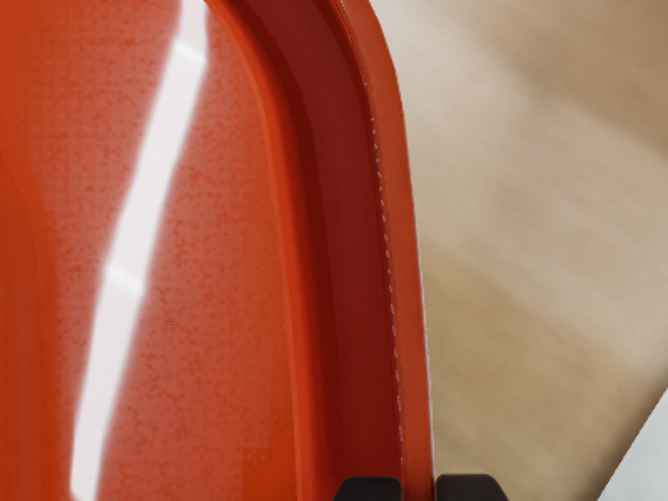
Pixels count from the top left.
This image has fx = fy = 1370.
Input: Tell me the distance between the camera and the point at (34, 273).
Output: About 9.9 centimeters.
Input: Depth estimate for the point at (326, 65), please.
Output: About 10.7 centimeters.
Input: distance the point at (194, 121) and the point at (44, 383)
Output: About 2.2 centimeters.
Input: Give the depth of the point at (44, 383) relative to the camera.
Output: About 9.9 centimeters.
